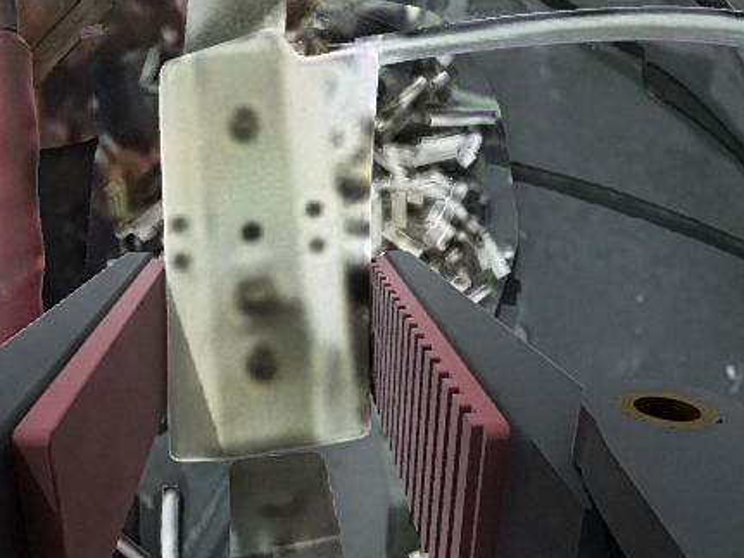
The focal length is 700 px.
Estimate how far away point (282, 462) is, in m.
0.122
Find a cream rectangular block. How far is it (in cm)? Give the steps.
Position in the image: (306, 211)
Endpoints: (165, 275), (371, 275)
Apparent span = 371 − 165 = 206 px
Physical span ≈ 3.3 cm
Depth = focal length × physical span / apparent span = 700 × 3.3 / 206 = 11.2 cm
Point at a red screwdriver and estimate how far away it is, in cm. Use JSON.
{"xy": [6, 114], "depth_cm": 16.7}
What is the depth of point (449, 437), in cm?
6.4
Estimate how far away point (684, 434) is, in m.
0.042
